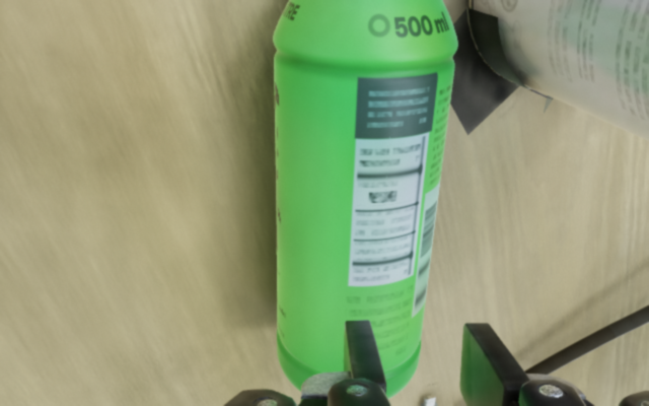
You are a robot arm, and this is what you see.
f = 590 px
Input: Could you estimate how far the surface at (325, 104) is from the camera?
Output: About 193 mm.
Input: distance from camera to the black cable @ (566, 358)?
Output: About 352 mm.
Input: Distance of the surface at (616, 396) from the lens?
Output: About 422 mm.
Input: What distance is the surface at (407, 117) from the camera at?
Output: About 194 mm.
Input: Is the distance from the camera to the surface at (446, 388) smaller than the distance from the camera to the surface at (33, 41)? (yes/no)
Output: No.
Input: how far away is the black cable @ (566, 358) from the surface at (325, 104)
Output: About 249 mm.
